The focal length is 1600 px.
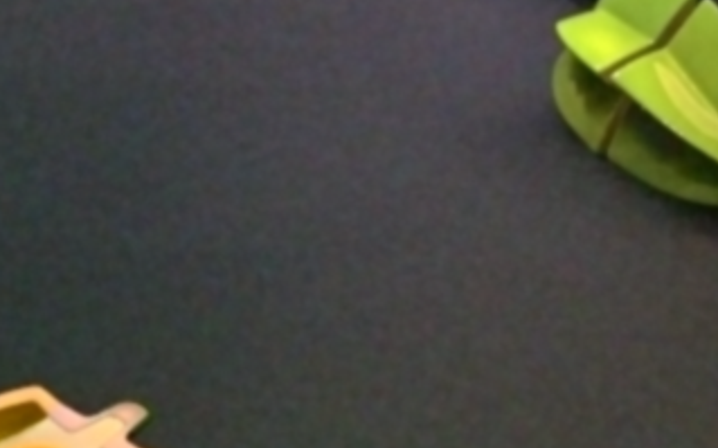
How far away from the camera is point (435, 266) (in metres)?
0.36

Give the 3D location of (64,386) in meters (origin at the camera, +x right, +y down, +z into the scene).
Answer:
(-0.054, 0.030, 0.303)

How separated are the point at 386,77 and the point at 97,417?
0.697 feet

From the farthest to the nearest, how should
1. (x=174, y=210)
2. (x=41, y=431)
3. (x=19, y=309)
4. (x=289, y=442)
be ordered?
(x=174, y=210)
(x=19, y=309)
(x=289, y=442)
(x=41, y=431)

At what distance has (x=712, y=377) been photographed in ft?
1.09

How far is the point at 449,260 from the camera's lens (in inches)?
14.23

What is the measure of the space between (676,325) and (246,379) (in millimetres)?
99

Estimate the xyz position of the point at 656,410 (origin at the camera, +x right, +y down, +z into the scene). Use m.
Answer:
(0.060, 0.038, 0.319)

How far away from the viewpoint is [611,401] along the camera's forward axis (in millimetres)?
320

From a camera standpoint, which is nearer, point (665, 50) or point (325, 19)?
point (665, 50)

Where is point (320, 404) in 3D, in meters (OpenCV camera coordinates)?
(-0.007, 0.034, 0.308)

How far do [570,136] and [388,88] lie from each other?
5.2 cm

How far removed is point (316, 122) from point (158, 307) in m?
0.10

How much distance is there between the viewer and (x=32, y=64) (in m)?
0.42

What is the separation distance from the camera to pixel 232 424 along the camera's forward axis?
29.9cm

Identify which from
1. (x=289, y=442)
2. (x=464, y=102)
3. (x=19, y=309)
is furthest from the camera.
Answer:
(x=464, y=102)

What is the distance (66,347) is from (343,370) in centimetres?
5.3

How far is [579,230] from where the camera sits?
0.38 m

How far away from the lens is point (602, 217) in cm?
38.9

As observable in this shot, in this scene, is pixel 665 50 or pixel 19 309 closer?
pixel 19 309

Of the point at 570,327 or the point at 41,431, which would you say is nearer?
the point at 41,431

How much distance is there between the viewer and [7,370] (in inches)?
12.00

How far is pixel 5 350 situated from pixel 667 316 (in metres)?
0.14
